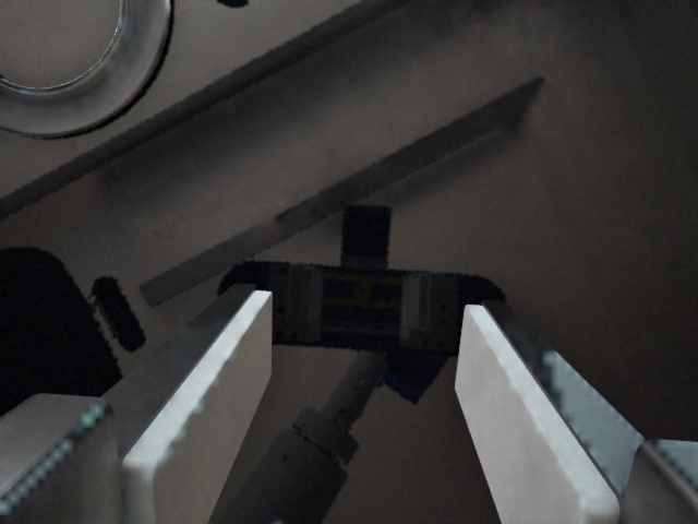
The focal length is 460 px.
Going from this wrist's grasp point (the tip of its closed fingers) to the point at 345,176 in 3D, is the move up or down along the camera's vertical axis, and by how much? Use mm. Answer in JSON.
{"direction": "up", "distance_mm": 37}

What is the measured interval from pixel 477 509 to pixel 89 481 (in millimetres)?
112

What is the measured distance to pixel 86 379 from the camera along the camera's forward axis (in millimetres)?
121

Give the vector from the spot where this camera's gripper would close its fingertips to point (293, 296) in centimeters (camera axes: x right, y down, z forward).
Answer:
(-1.7, -0.6, 3.2)

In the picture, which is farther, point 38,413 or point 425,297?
point 425,297

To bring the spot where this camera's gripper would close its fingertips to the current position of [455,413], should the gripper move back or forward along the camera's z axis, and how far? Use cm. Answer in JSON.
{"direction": "forward", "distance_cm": 3.2}

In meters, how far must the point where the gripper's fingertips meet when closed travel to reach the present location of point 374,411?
0.041

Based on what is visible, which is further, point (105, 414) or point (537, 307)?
point (537, 307)

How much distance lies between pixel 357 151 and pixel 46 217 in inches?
3.27

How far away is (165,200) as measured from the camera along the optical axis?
4.64 inches

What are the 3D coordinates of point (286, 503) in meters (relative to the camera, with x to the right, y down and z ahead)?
(-0.017, 0.064, 0.121)

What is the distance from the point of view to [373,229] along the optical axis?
117mm

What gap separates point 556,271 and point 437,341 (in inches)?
1.38

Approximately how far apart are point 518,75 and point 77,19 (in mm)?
112

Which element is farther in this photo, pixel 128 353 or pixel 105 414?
pixel 128 353

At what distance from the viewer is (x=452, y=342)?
0.386ft

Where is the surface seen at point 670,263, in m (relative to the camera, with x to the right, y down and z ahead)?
(0.081, 0.000, 0.115)

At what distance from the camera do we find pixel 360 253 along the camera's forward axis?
117 mm

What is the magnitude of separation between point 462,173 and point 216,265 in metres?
0.068

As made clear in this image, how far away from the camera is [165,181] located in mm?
118

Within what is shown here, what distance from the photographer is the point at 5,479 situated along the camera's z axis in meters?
0.028

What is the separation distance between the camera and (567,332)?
0.117 m

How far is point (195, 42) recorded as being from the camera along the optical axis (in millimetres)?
115

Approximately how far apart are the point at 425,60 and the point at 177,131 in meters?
0.066

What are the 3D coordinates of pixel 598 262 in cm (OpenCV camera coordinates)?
(6.3, 0.0, 11.5)
